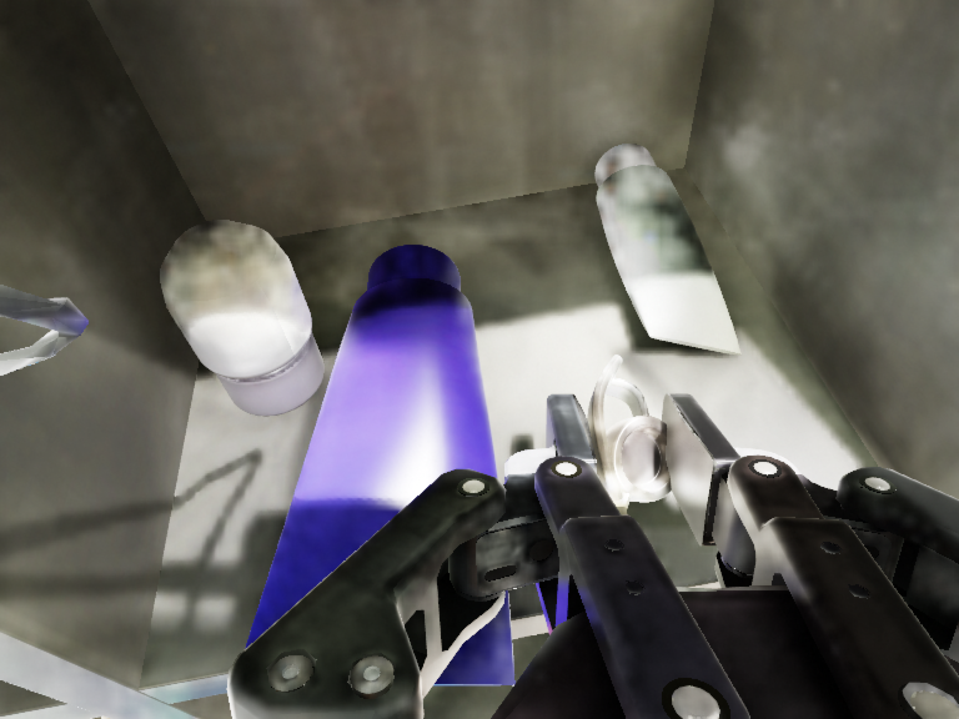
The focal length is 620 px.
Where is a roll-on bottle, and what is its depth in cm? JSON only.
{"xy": [226, 278], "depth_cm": 18.8}
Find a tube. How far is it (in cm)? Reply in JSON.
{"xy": [661, 296], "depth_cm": 22.9}
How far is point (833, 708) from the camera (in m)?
0.072
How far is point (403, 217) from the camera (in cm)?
30.6
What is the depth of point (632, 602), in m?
0.081
